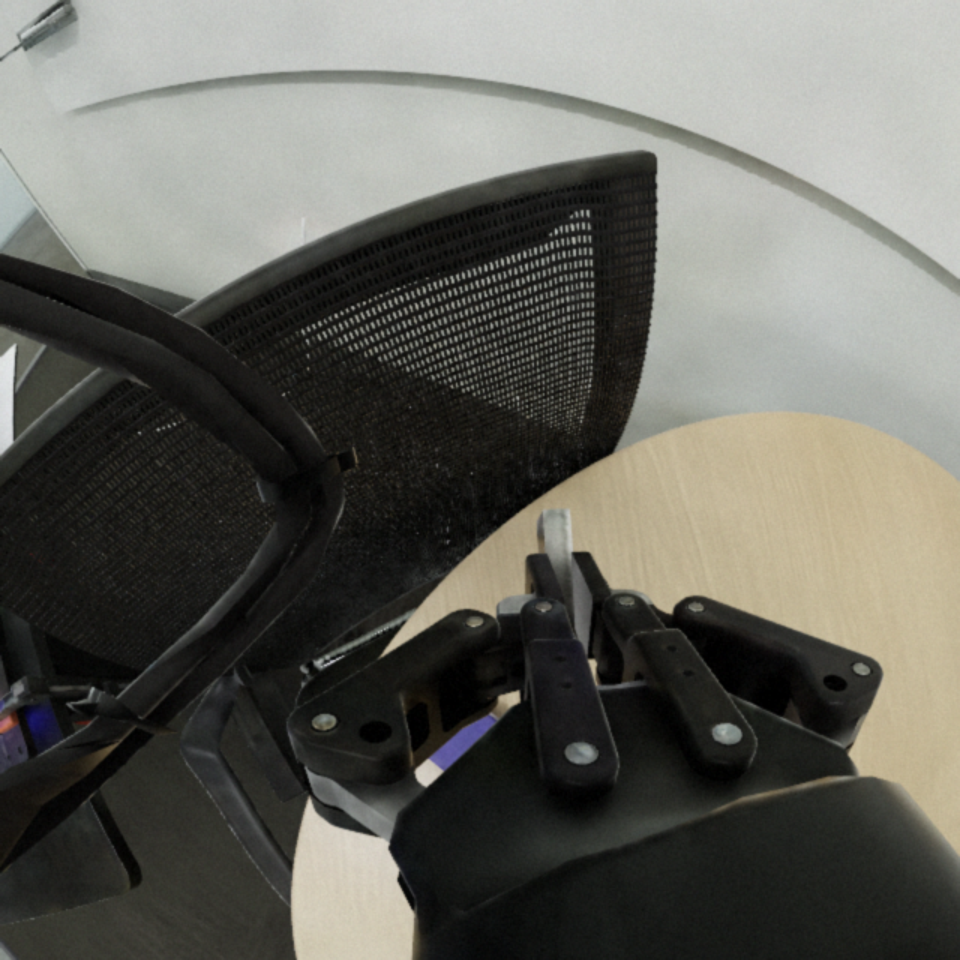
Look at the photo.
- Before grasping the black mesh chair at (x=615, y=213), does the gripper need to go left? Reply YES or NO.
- NO.
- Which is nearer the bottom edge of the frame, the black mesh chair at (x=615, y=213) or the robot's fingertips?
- The robot's fingertips are nearer the bottom of the frame than the black mesh chair at (x=615, y=213).
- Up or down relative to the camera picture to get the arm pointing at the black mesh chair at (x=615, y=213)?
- For pointing at the black mesh chair at (x=615, y=213), the required shift in the wrist image is up.
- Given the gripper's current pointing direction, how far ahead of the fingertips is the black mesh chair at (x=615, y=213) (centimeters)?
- The forward distance from the fingertips along the gripper's pointing direction to the black mesh chair at (x=615, y=213) is 10.4 centimetres.
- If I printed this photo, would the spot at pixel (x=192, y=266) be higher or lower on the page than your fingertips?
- The spot at pixel (x=192, y=266) is higher in the photo.
